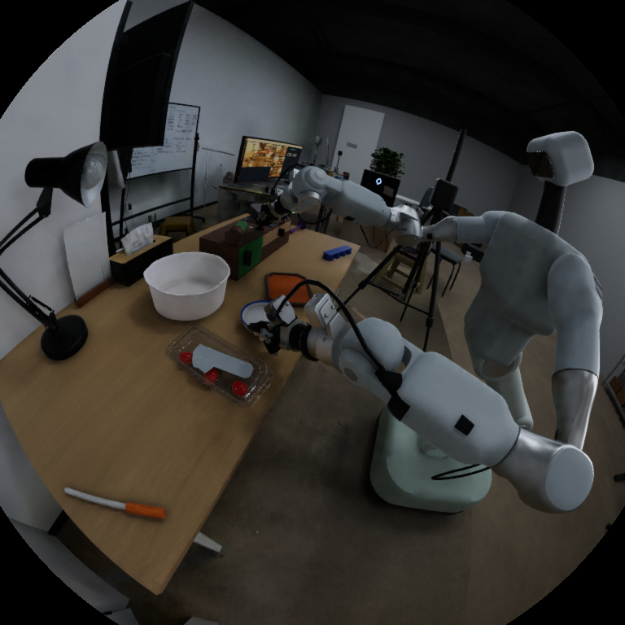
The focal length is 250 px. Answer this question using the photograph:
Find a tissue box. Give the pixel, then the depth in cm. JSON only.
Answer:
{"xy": [120, 255], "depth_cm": 61.4}

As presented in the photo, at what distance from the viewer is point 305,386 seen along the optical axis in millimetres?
1384

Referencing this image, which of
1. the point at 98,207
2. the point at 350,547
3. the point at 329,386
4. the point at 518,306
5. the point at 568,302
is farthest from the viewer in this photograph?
the point at 329,386

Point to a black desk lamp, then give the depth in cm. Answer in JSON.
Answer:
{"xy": [82, 162], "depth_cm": 22.2}

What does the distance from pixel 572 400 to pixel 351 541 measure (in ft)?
3.267

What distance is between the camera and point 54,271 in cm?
42.0

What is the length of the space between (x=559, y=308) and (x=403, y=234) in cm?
51.7

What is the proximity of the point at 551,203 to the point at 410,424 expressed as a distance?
23.51 inches

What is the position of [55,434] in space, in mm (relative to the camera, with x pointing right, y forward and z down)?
(-467, 249, 221)

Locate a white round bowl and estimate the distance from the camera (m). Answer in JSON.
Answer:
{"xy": [183, 281], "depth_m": 0.689}

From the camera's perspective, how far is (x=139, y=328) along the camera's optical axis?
513 millimetres

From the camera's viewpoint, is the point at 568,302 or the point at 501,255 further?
the point at 501,255

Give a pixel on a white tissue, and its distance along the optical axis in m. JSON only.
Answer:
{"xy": [138, 237], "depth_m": 0.660}

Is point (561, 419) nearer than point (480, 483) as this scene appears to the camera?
Yes

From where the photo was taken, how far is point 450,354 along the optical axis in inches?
73.68

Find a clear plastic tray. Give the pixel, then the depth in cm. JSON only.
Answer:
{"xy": [228, 370], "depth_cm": 43.7}

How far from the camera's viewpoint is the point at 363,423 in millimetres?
1249

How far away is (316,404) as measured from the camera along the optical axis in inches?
51.15

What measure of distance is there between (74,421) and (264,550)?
0.846 meters

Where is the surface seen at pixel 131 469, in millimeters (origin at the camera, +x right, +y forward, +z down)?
(-286, 272, 248)

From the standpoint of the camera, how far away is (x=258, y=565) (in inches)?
23.63

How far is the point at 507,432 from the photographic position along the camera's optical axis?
0.226m
